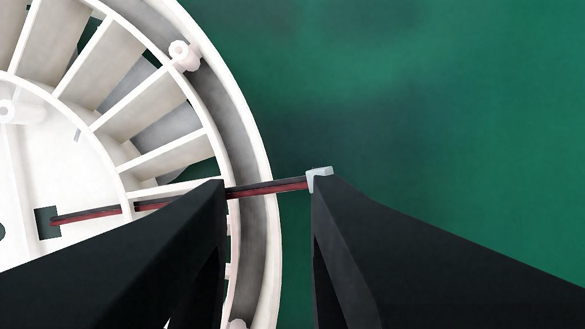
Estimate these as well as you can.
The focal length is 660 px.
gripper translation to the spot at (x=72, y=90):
4.4 cm left, 1.3 cm up and 2.6 cm forward.
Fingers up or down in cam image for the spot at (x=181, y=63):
Up.
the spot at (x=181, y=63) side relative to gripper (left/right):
Left.
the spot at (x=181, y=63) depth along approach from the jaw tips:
2.5 cm.
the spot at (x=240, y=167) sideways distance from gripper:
0.8 cm left.
